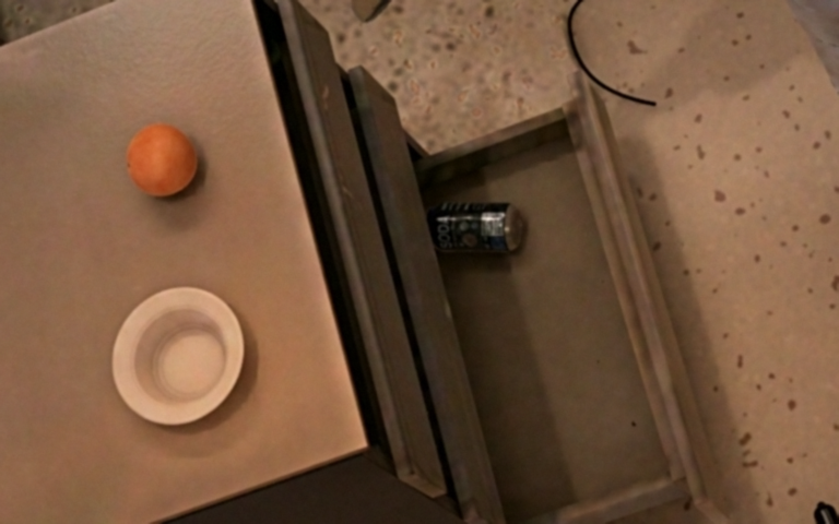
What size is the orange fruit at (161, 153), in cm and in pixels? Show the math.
Actual span ≈ 8.0 cm
Edge pixels: (161, 123), (161, 195)
Apparent span = 195 - 123 = 72 px
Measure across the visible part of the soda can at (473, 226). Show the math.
Actual span ≈ 6.4 cm
Edge pixels: (473, 203), (473, 250)
Apparent span = 250 - 203 = 47 px
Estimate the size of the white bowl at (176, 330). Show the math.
Actual span ≈ 15.4 cm
Edge pixels: (178, 288), (178, 424)
Apparent span = 424 - 288 = 136 px
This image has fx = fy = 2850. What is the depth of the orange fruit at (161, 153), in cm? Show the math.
Distance = focal length · actual span / apparent span = 2850 · 8.0 / 72 = 316.7 cm
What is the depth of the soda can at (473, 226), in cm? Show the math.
Distance = focal length · actual span / apparent span = 2850 · 6.4 / 47 = 388.1 cm
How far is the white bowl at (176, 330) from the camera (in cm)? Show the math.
Distance = focal length · actual span / apparent span = 2850 · 15.4 / 136 = 322.7 cm
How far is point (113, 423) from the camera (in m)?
3.17
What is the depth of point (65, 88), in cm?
330.4
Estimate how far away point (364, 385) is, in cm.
330.5
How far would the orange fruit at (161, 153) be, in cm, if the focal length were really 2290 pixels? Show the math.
Distance = focal length · actual span / apparent span = 2290 · 8.0 / 72 = 254.4 cm
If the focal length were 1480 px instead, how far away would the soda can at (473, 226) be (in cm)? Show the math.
Distance = focal length · actual span / apparent span = 1480 · 6.4 / 47 = 201.5 cm
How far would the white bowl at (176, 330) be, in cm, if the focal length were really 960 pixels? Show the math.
Distance = focal length · actual span / apparent span = 960 · 15.4 / 136 = 108.7 cm
